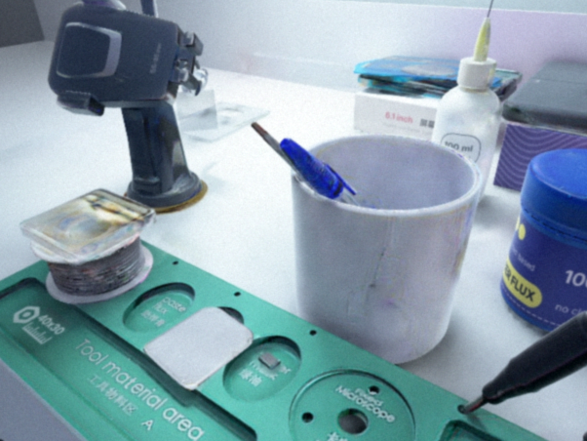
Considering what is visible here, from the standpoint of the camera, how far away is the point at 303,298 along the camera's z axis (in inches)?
8.80

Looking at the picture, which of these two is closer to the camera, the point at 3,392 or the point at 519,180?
the point at 3,392

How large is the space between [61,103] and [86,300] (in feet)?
0.437

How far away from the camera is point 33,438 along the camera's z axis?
161mm

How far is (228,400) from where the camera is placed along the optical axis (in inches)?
6.97

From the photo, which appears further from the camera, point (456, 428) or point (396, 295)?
point (396, 295)

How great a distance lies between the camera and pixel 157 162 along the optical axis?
336mm

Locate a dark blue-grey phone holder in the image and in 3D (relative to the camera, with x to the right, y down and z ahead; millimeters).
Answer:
(106, 49), at (-118, -108, 288)

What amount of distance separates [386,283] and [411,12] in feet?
1.437

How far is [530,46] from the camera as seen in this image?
1.540ft

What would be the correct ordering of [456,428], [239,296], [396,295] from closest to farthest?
[456,428]
[396,295]
[239,296]

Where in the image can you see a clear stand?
(198, 122)

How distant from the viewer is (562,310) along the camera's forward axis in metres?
0.223

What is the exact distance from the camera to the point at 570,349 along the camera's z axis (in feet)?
0.426

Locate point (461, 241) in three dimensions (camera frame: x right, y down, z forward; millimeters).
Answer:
(71, 9, 192)

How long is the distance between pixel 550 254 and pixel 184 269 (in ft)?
0.605

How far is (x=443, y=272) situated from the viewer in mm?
194

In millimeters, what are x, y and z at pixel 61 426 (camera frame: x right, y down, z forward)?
(-84, 75, 165)

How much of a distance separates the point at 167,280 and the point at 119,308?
1.12 inches

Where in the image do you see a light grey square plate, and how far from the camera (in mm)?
[181,345], 200 mm
